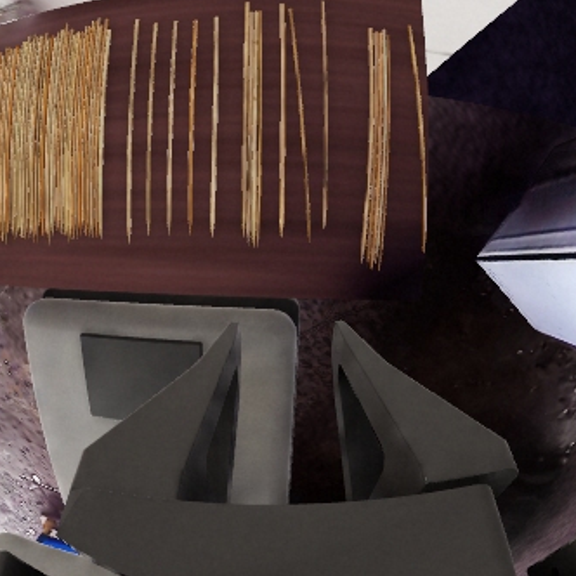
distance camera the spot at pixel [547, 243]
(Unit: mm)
roughly 488 millimetres

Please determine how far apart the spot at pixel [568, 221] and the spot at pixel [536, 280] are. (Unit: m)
roughly 0.11 metres

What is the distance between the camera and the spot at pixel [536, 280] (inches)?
roughly 19 inches

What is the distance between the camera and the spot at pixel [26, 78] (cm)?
roughly 31 centimetres

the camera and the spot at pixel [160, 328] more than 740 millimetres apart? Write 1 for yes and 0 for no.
0

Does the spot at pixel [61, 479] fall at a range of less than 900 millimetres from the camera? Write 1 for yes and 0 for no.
1

